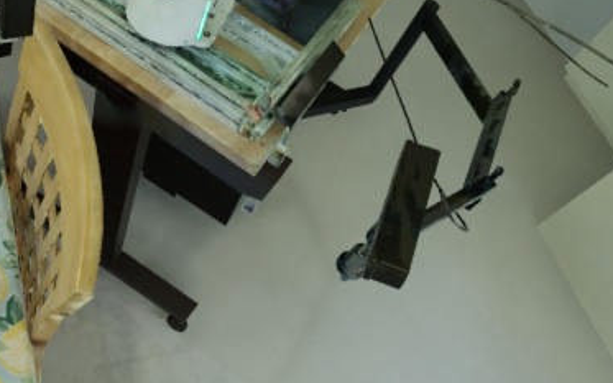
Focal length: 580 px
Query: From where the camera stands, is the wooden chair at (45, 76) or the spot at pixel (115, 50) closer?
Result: the wooden chair at (45, 76)
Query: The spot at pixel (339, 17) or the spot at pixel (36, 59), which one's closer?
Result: the spot at pixel (36, 59)
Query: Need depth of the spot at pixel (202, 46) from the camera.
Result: 1.033 m
